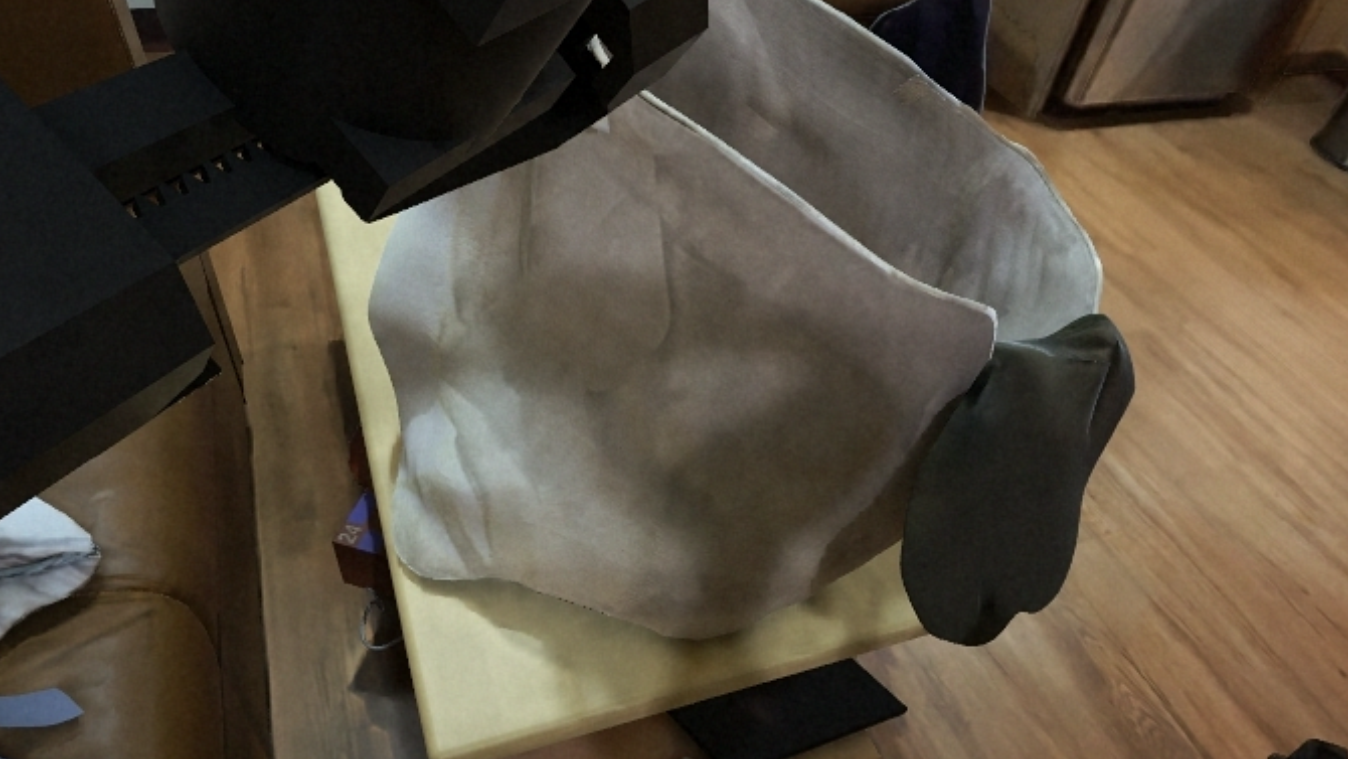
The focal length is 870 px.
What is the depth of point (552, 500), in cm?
64.4
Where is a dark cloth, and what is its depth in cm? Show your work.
Pixel: (1031, 435)
Edge pixels: (949, 641), (1064, 326)
Span in the image = √((1064 − 949)² + (641 − 326)²) = 335 px
Real span ≈ 20.9 cm
Distance from the camera = focal length × real span / span in the image = 870 × 20.9 / 335 = 54.3 cm
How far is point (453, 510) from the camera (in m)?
0.681
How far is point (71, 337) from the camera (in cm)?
10.4
